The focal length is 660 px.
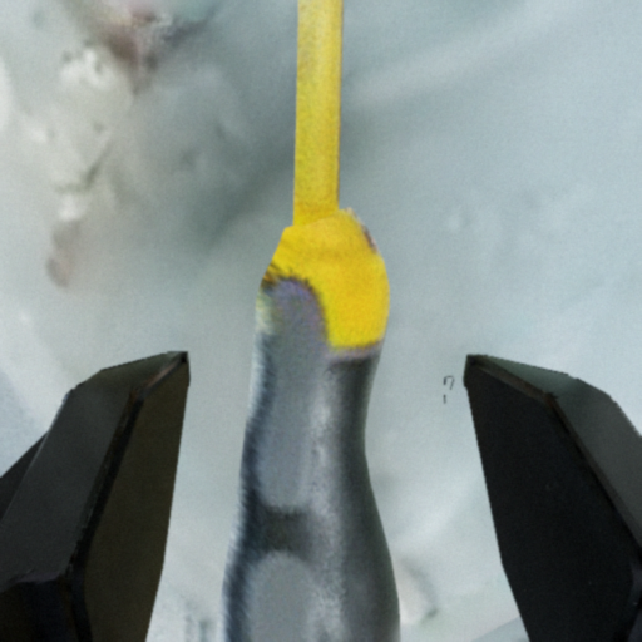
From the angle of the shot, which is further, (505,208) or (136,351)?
(136,351)

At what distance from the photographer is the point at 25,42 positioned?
0.406 ft

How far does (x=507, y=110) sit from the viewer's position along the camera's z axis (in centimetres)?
10.4

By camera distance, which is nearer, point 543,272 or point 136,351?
point 543,272

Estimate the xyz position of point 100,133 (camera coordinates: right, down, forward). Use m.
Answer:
(-0.041, -0.035, 0.123)

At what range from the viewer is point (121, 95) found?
0.397 ft

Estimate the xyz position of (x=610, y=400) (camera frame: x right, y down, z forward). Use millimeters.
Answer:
(33, 9, 74)

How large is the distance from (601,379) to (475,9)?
0.205ft

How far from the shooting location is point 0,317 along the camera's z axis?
0.453 feet

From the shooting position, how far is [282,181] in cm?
11.6

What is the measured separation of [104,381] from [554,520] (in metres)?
0.053

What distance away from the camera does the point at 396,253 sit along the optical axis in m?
0.113

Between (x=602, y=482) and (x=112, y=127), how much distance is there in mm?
103

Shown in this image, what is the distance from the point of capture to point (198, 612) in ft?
0.460

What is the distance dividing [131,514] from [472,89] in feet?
0.264

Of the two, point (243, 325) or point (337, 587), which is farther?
point (243, 325)

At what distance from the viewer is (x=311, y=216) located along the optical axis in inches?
4.09
